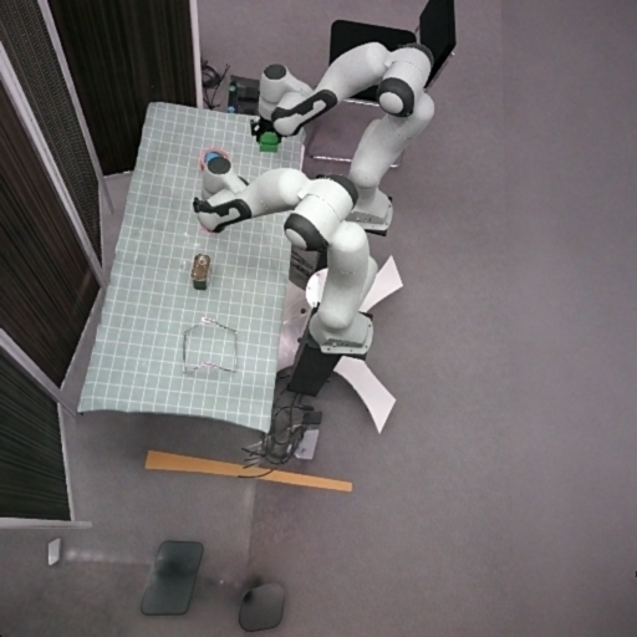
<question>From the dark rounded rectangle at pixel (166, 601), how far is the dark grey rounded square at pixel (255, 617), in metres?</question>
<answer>About 0.36 metres apart.</answer>
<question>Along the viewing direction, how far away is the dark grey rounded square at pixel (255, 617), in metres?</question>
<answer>Its depth is about 2.27 metres.</answer>
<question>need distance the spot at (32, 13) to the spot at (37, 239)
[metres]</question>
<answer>Roughly 0.63 metres.</answer>
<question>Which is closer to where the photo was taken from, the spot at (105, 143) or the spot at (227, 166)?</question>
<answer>It's the spot at (227, 166).</answer>
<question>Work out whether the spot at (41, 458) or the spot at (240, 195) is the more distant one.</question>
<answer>The spot at (41, 458) is deeper.</answer>
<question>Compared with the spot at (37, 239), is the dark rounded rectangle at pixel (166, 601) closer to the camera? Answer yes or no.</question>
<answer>no</answer>
